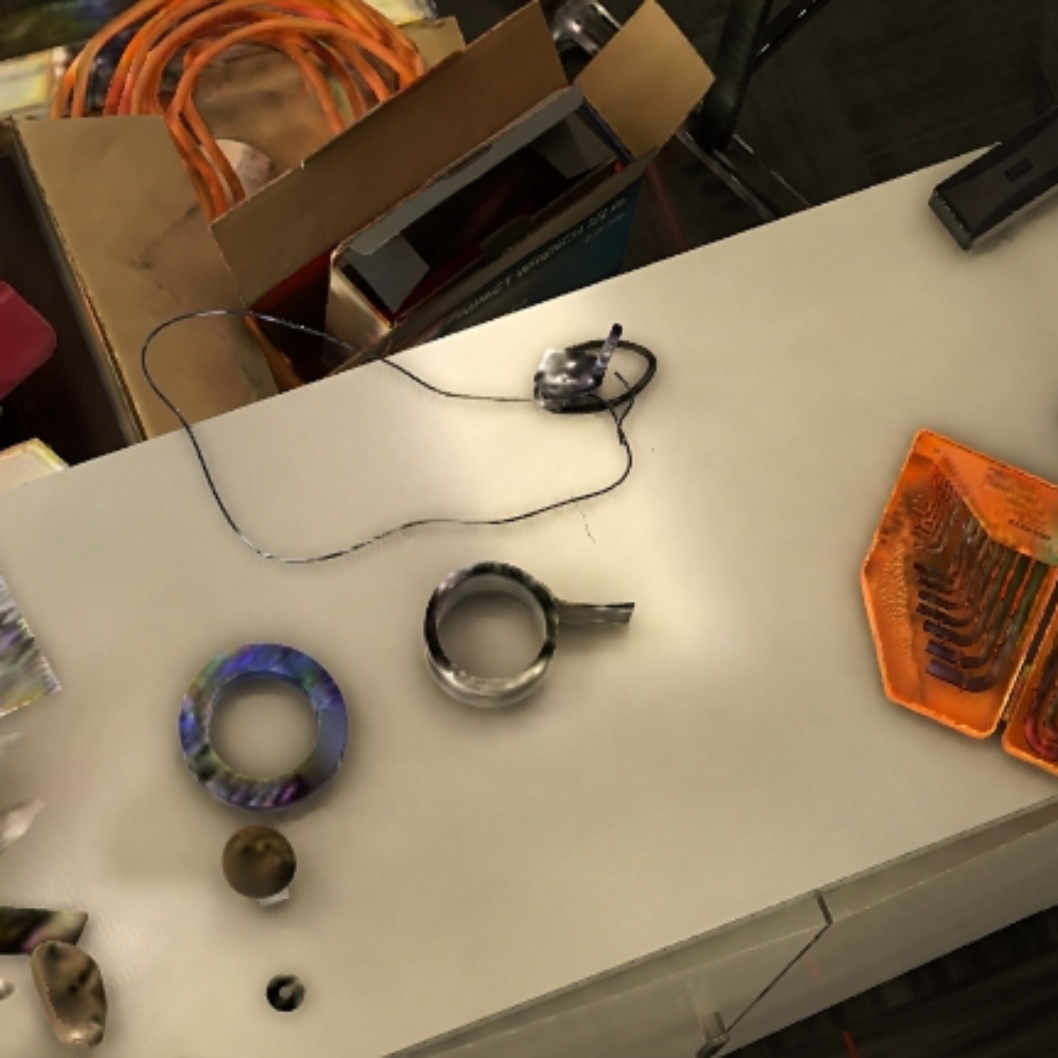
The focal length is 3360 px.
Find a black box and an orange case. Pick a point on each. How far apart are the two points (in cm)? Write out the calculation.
Black box: at (1046, 157), depth ≈ 241.1 cm
Orange case: at (929, 564), depth ≈ 233.7 cm
Gap in the image plane ≈ 30.5 cm
Depth gap = 241.1 − 233.7 = 7.4 cm
Straight-line distance = √(gap in the image plane² + depth gap²) = √(30.5² + 7.4²) = 31.4 cm
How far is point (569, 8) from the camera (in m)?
3.49
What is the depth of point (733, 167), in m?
3.46
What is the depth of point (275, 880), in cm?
219.5
